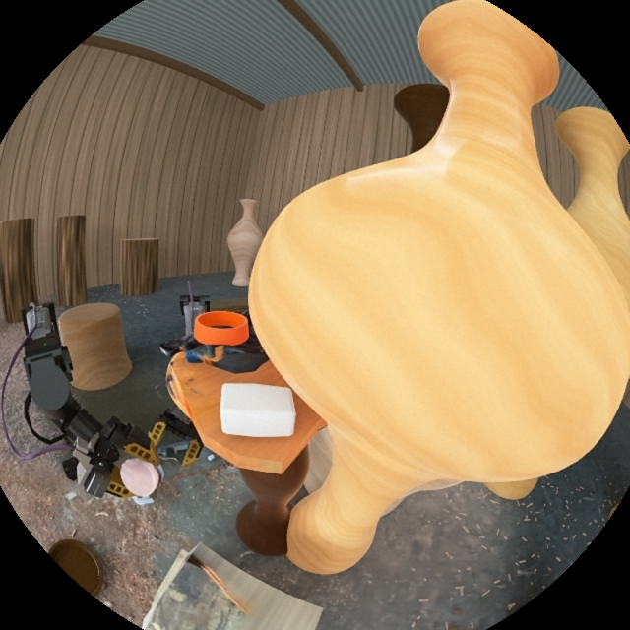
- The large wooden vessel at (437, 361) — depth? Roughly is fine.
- 9 cm.
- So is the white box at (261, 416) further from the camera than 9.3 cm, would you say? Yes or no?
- Yes.
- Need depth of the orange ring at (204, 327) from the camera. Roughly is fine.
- 24 cm.
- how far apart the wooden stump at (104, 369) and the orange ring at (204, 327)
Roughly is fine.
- 91 cm.
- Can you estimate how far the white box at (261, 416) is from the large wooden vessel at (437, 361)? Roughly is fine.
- 13 cm.
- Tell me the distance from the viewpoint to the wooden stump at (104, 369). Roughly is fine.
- 74 cm.
